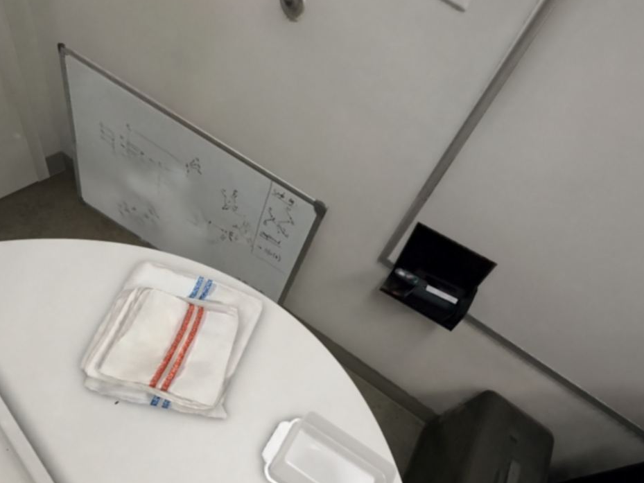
Does the folded towel at (191, 352) surpass 24 centimeters in width? Answer yes or no.
No.
What distance separates the butter dish at (279, 434) from the camera, in centimeters?
54.7
